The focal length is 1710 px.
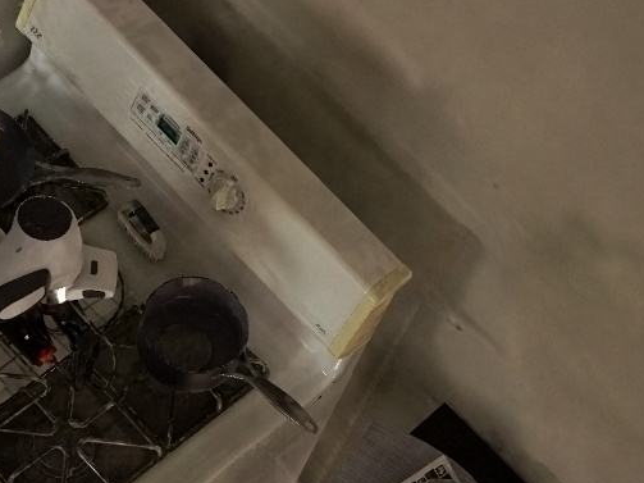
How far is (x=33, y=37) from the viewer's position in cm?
275.0

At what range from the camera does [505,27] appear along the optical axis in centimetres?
228.9

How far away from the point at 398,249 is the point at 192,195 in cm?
35.9

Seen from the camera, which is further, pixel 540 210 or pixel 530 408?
pixel 530 408

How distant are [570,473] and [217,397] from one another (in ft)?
1.982

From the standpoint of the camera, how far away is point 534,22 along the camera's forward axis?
224.2 cm

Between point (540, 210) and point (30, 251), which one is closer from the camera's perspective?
point (30, 251)

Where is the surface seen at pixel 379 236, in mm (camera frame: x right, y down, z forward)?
(94, -8, 2797)

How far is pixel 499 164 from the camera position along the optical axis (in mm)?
2462

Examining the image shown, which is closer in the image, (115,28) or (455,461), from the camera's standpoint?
(115,28)

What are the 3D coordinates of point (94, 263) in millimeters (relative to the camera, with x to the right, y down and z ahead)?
(-310, 30, 2324)

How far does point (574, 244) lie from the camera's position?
244.0 cm

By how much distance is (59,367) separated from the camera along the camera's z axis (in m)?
2.304

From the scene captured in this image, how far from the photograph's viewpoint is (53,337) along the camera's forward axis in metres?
2.642

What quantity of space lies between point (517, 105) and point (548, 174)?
111mm

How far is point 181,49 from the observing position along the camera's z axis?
2.636 m

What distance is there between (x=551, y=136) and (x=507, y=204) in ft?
0.606
